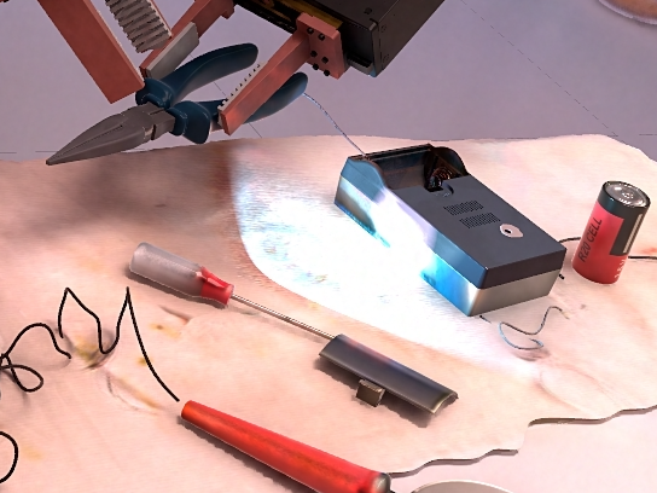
Question: In this picture, how far from the camera is pixel [302, 141]? Tell me briefly.
Answer: Estimated at 41.1 in.

Question: For this image, determine the depth of pixel [250, 114]. Tell me briefly.
Answer: It's roughly 35.1 in from the lens.

Question: From where this photo was taken, how far away is the dark grey rectangular box at pixel [457, 250]? Tell me briefly.
Answer: I'd estimate 35.9 in.

Question: Tell which is farther away: the red handled soldering iron at pixel [257, 440] or the red battery at pixel [603, 247]. Tell me briefly.
Answer: The red battery is the more distant one.

Question: What's the depth to the small screwdriver at pixel [184, 278]? Tell me briefly.
Answer: Depth: 33.5 in.

